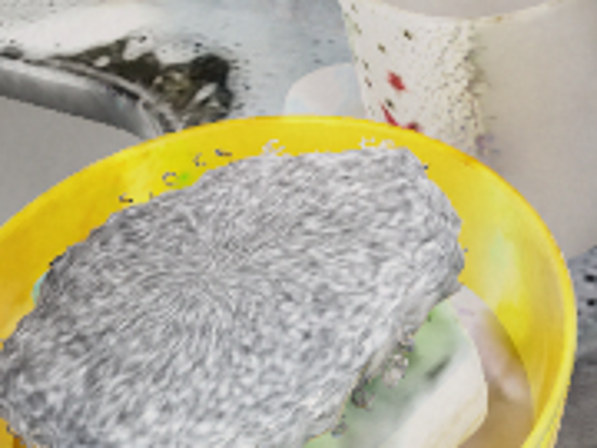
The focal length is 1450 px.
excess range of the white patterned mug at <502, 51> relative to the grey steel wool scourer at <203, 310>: 7.0 centimeters
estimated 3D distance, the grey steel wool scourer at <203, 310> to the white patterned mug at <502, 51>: 11.6 centimeters
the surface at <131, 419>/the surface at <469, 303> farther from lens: The surface at <469, 303>
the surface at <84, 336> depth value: 29.8 centimeters
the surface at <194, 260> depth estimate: 30.1 centimeters
